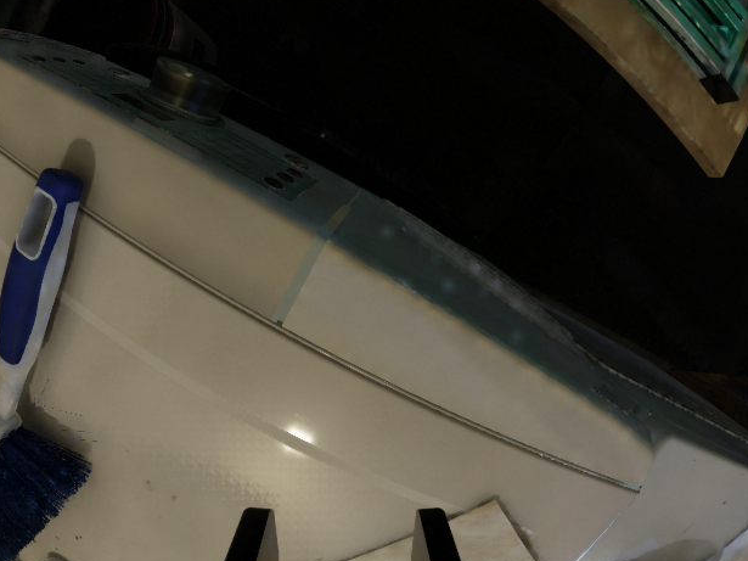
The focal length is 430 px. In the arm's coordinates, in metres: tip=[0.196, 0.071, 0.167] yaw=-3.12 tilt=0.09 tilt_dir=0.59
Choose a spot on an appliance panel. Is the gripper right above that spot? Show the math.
Appliance panel: at (428, 323)
Going straight down, the gripper lands at: (357, 393)
Offset right in the image ≈ 0.029 m
Offset up in the image ≈ 0.031 m
Image right, in the arm's axes = (cos(yaw), sin(yaw)) = (cos(-3.12), sin(-3.12)) = (-1.000, -0.022)
Image up, in the arm's axes = (-sin(yaw), cos(yaw)) = (0.022, -1.000)
Move = offset right · image right + offset up · image up = 0.029 · (-1.000, -0.022) + 0.031 · (0.022, -1.000) = (-0.028, -0.032) m
Goal = tip + move = (0.196, 0.071) + (-0.028, -0.032) = (0.168, 0.039) m
Length of the move = √((-0.028)² + (-0.032)²) = 0.043 m
Lined up (within 0.02 m)? 0.043 ≥ 0.02, so no
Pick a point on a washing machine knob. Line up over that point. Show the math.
Washing machine knob: at (183, 84)
Going straight down, the gripper lands at: (357, 393)
Offset right in the image ≈ -0.101 m
Offset up in the image ≈ 0.145 m
Image right, in the arm's axes = (cos(yaw), sin(yaw)) = (cos(-3.12), sin(-3.12)) = (-1.000, -0.022)
Image up, in the arm's axes = (-sin(yaw), cos(yaw)) = (0.022, -1.000)
Move = offset right · image right + offset up · image up = -0.101 · (-1.000, -0.022) + 0.145 · (0.022, -1.000) = (0.104, -0.143) m
Goal = tip + move = (0.196, 0.071) + (0.104, -0.143) = (0.300, -0.072) m
Length of the move = √(0.104² + (-0.143)²) = 0.177 m
Lined up before moving (within 0.02 m)? 0.177 ≥ 0.02, so no
